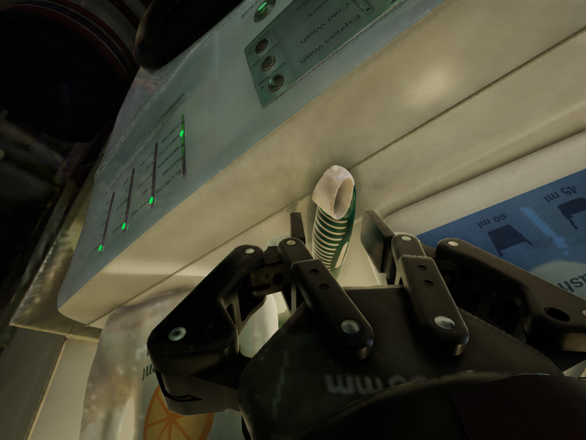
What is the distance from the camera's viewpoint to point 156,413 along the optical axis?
6.65 inches

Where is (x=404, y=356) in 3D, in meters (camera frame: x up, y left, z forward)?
(-0.036, -0.029, 0.072)

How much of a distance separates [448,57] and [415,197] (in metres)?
0.09

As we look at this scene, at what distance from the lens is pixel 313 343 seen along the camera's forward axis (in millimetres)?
76

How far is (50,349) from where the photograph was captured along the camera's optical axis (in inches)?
12.84

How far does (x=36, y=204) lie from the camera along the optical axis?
605 millimetres

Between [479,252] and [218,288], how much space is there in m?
0.11

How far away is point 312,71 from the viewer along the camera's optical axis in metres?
0.13

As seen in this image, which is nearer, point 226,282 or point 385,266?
point 226,282

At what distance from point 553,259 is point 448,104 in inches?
3.56

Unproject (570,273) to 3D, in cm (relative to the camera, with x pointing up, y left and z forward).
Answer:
(-2.5, -12.8, 12.7)

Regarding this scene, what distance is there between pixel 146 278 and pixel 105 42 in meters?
0.58

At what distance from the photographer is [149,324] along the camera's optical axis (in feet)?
0.69

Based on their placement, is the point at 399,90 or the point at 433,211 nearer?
the point at 399,90

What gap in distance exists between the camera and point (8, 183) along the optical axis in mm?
580

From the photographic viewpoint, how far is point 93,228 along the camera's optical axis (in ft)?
0.79

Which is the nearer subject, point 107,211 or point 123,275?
point 123,275
